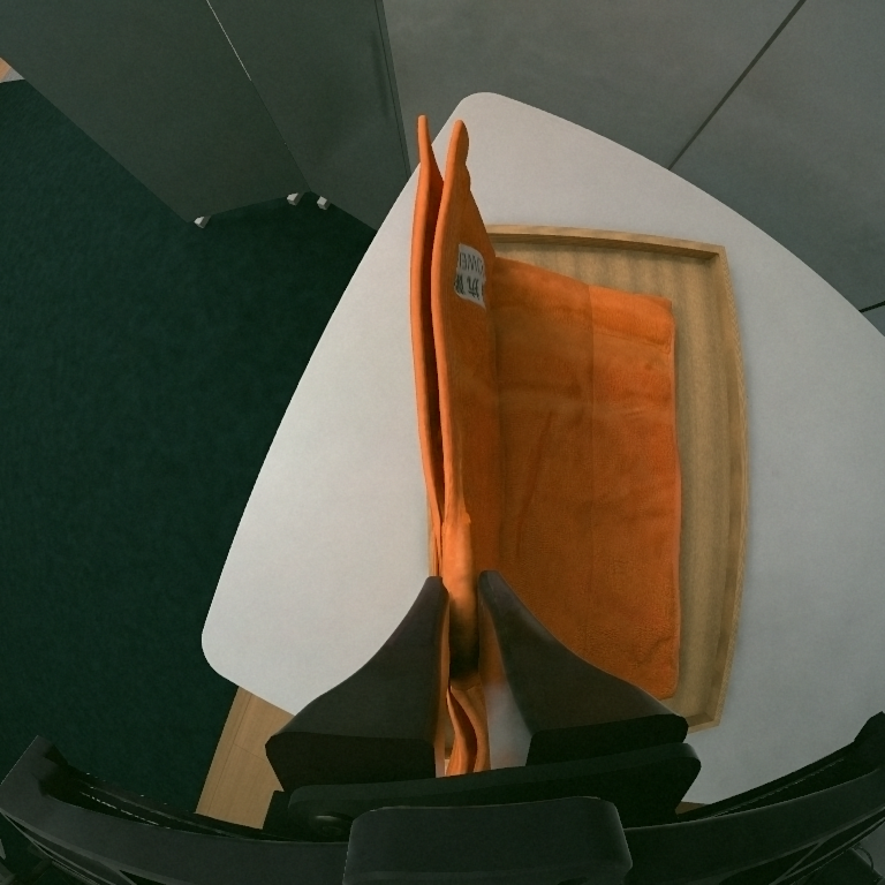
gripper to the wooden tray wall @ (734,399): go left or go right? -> To center on the wooden tray wall @ (734,399), the arm must translate right.
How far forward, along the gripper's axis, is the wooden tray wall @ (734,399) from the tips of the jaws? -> Depth-wise, along the approach, the wooden tray wall @ (734,399) lies in front of the fingers by 8.3 inches.
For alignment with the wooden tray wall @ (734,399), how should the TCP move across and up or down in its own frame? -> Aligning the claw with the wooden tray wall @ (734,399) in the gripper frame takes 9.2 inches to the right and 0.8 inches up.
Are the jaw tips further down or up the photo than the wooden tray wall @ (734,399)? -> The jaw tips are further down in the photo.
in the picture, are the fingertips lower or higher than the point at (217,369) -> In the picture, the fingertips appear lower than the point at (217,369).
